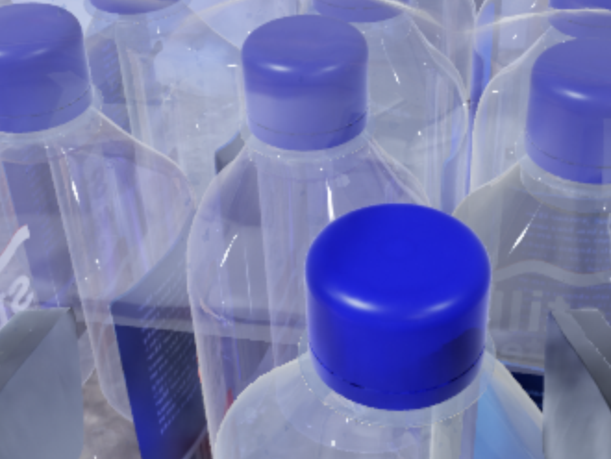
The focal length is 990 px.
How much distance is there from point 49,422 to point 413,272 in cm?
5.5

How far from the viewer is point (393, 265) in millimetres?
148

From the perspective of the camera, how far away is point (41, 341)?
0.121 m

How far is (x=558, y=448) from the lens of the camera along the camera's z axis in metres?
0.128

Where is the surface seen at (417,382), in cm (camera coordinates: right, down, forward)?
(1.7, 2.3, 14.9)

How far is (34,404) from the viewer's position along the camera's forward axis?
120 mm

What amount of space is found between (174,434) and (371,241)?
13.9cm

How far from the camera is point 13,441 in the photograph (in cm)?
11.2

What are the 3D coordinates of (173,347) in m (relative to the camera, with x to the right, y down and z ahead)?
(-0.034, 0.031, 0.259)

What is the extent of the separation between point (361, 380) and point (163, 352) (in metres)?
0.115

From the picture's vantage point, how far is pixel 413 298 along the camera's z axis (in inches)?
5.60

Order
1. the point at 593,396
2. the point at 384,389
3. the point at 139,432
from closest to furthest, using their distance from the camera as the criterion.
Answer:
1. the point at 593,396
2. the point at 384,389
3. the point at 139,432

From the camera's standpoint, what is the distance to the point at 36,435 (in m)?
0.121

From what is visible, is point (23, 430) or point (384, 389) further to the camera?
point (384, 389)

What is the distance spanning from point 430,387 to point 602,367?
4.2 centimetres

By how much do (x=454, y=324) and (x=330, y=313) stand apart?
0.018 m

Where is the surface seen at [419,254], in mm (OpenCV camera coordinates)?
(17, 4, 150)

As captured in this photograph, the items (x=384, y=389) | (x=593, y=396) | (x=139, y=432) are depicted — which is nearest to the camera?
(x=593, y=396)

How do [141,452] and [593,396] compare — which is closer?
[593,396]

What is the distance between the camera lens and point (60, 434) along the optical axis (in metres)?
0.131

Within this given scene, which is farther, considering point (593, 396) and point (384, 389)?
point (384, 389)

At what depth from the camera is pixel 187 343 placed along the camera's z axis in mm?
267
